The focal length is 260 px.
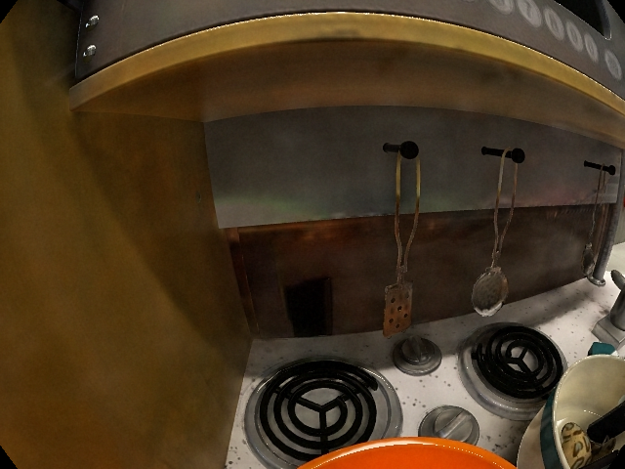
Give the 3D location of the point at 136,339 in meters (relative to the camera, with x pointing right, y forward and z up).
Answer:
(-0.078, 0.090, -0.047)

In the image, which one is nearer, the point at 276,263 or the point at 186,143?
the point at 186,143

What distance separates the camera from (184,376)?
0.123 m

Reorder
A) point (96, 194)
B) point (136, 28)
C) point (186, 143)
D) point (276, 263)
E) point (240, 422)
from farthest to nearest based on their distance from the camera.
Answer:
point (276, 263), point (240, 422), point (186, 143), point (96, 194), point (136, 28)

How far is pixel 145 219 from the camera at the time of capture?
0.110 m

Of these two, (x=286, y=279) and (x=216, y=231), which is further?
(x=286, y=279)

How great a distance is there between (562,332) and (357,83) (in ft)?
1.196

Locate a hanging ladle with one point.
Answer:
[589, 256]

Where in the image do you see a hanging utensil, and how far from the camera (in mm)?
(488,302), 203 mm

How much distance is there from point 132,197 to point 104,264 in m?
0.036

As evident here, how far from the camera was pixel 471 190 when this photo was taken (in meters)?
0.202

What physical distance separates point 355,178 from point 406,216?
0.077m

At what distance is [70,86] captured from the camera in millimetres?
53

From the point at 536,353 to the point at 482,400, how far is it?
0.286 feet

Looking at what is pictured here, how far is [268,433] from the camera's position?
15.3cm

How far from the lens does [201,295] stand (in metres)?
0.168

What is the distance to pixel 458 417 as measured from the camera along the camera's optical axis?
0.141 meters

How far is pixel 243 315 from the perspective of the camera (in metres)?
0.264

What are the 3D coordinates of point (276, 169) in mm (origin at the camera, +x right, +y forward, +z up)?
(-28, 195, 50)

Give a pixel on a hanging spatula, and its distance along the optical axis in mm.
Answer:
[389,329], 197 mm

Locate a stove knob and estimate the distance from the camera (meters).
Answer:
(418, 356), 0.220 meters
